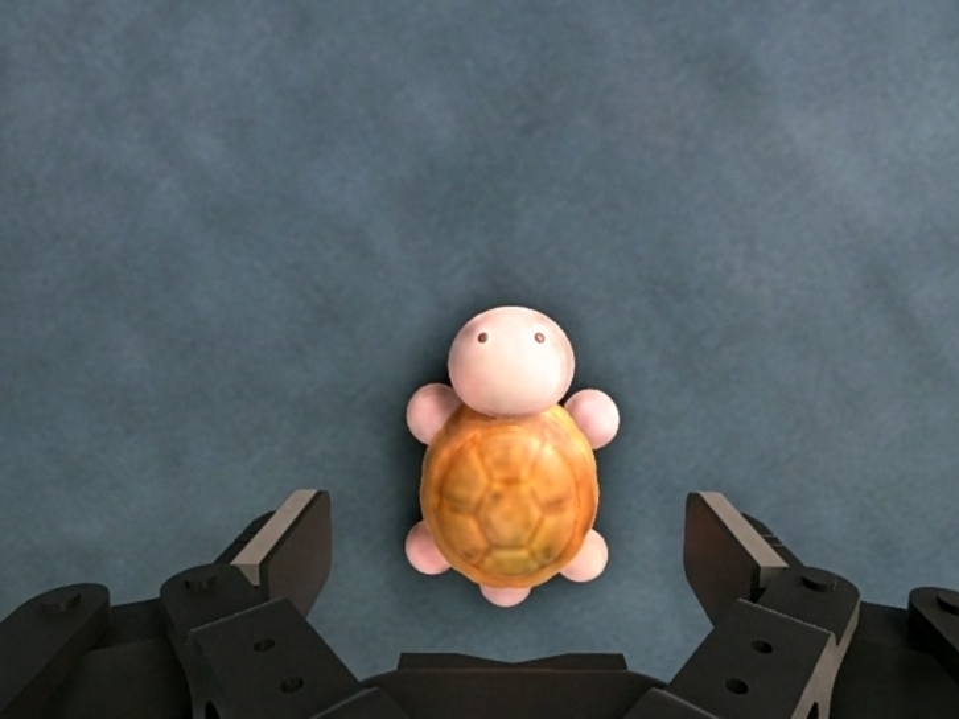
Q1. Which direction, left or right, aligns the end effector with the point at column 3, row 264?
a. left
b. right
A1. a. left

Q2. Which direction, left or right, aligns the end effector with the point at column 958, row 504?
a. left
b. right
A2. b. right

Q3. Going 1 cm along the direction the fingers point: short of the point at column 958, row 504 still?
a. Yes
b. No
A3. a. Yes

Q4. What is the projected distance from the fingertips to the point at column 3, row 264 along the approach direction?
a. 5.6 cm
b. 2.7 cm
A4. b. 2.7 cm

